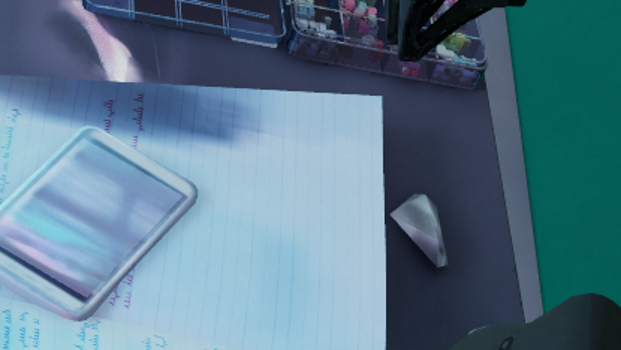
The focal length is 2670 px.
Q: What's the as-the-crow-flies distance from the white phone @ [51, 219] to the silver-grey angular scrap @ [409, 214] (m)? Number only.
A: 0.24
Q: I'd like to know the distance between pixel [347, 344] and pixel [386, 190]. I need it in m. Number only.
A: 0.18
Q: What's the distance to the silver-grey angular scrap @ [409, 214] from the camera position (m)? Number only.
A: 1.51
Q: Estimate depth: pixel [347, 344]. I need it in m. Number only.
A: 1.37
Q: Report the depth value at pixel [386, 190]. I need it in m. Number only.
A: 1.53
